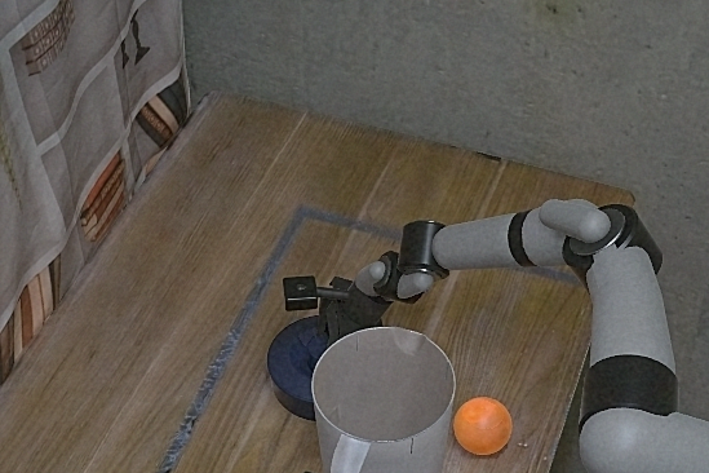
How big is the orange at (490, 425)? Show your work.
Physical span ≈ 7.7 cm
Edges: (453, 425), (512, 425)
Span in pixels = 512 − 453 = 59 px
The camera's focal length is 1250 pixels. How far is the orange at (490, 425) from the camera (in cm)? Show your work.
Distance = focal length × physical span ÷ span in pixels = 1250 × 7.7 ÷ 59 = 163.1 cm
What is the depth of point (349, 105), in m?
2.059
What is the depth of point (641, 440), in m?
1.079
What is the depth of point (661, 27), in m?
1.766
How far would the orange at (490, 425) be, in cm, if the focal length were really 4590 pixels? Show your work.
Distance = focal length × physical span ÷ span in pixels = 4590 × 7.7 ÷ 59 = 599.0 cm
